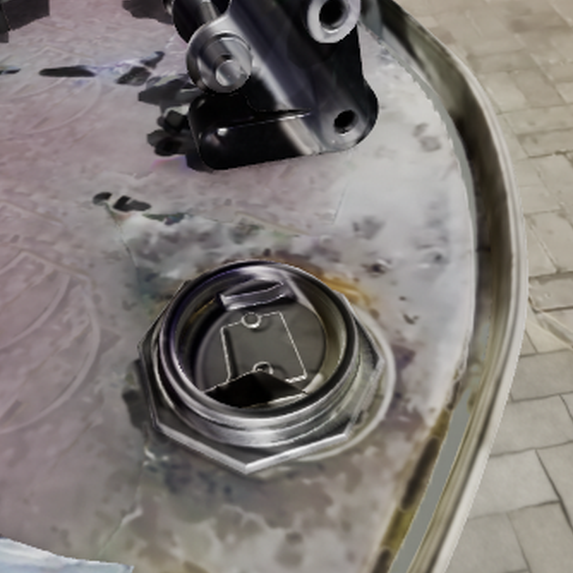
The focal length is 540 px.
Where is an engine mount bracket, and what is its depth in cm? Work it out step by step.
Pixel: (285, 24)
Edges: (187, 67), (358, 37)
Size in pixels = √((358 − 187)² + (67 − 37)²) = 174 px
True size ≈ 6.4 cm
Depth = focal length × true size ÷ size in pixels = 540 × 6.4 ÷ 174 = 19.9 cm
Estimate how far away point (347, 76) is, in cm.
21.0
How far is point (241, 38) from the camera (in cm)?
18.9
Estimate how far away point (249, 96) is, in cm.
20.8
